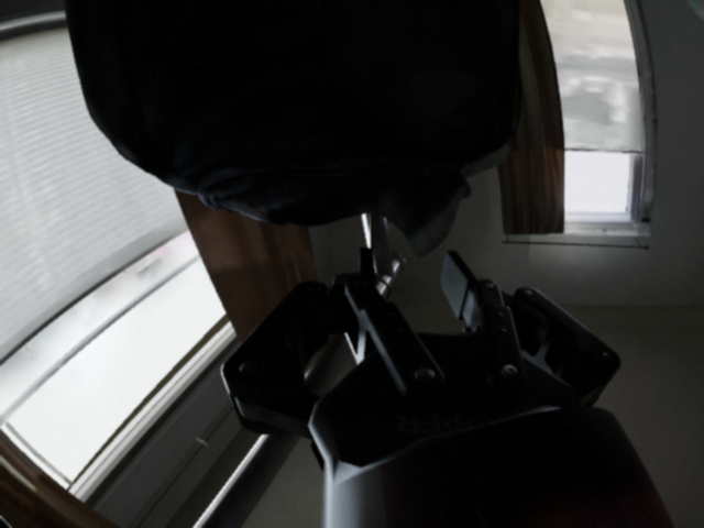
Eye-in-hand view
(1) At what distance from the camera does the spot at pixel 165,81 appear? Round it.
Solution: about 14 centimeters
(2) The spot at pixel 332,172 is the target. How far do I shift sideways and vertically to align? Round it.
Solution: left: 4 centimeters, then up: 5 centimeters
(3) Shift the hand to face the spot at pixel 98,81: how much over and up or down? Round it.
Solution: left: 20 centimeters, then up: 13 centimeters
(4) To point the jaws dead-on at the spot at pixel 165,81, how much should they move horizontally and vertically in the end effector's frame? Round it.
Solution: left: 15 centimeters, then up: 11 centimeters
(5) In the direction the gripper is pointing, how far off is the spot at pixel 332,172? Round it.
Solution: about 3 centimeters
